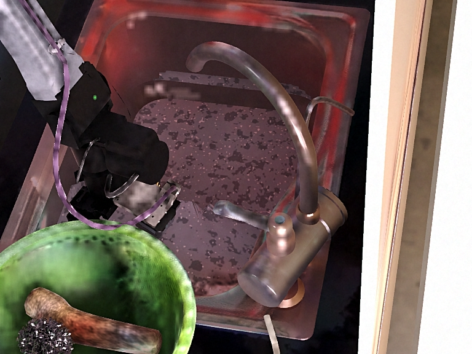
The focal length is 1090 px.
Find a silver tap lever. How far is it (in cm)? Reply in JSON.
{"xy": [235, 211], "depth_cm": 125.0}
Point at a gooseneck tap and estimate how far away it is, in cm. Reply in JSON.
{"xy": [267, 273], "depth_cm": 125.8}
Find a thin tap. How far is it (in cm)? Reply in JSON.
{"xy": [334, 103], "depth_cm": 132.0}
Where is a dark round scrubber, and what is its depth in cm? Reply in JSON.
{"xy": [37, 343], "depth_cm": 128.0}
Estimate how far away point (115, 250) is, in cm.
133.5
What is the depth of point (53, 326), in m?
1.287
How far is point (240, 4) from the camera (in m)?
1.678
